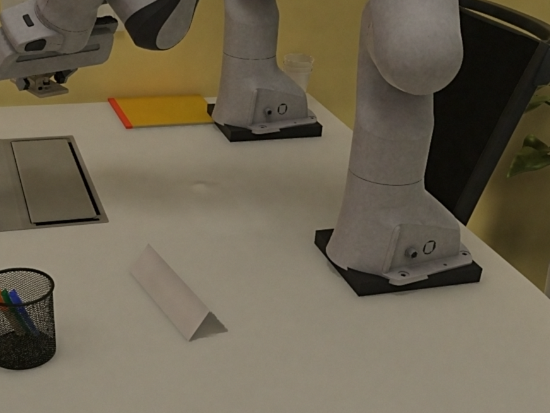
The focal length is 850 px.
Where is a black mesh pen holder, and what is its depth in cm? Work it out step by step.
Location: (29, 348)
Endpoints: (15, 267), (18, 369)
Size in pixels = sqrt((18 - 15)^2 + (369 - 267)^2) = 102 px
True size: about 12.8 cm
Distance = focal length * true size / size in pixels = 850 * 12.8 / 102 = 106.7 cm
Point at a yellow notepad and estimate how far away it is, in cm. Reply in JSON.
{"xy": [159, 107], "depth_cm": 187.9}
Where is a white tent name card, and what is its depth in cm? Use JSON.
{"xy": [187, 317], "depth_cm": 113.2}
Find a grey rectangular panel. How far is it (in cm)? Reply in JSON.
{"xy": [48, 192], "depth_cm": 147.6}
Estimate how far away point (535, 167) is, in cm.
214.1
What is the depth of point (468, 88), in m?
1.544
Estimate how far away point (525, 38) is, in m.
1.429
